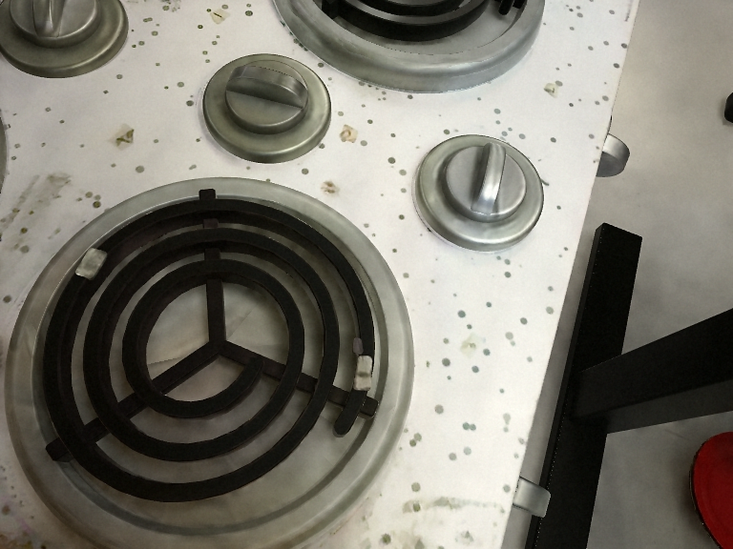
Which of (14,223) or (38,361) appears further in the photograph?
(14,223)

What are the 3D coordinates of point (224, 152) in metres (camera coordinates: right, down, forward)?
(-0.057, -0.049, 0.220)

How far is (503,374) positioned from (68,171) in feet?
0.60

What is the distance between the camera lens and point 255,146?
0.708ft

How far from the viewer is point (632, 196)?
936 millimetres

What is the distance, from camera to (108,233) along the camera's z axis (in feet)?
0.62

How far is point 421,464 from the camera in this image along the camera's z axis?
18.4cm

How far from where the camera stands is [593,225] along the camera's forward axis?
90.5 centimetres

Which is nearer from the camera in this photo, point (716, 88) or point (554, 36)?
point (554, 36)

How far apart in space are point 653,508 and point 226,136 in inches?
31.11

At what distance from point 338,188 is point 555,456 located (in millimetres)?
629

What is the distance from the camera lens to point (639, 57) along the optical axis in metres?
1.06

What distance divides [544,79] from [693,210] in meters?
0.84

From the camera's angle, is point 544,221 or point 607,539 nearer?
point 544,221

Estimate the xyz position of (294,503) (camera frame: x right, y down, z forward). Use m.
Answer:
(-0.022, 0.071, 0.166)

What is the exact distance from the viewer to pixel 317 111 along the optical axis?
22.6cm

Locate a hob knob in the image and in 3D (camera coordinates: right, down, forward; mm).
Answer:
(489, 168), at (47, -40, 206)

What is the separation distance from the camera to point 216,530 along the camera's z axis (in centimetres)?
16.1
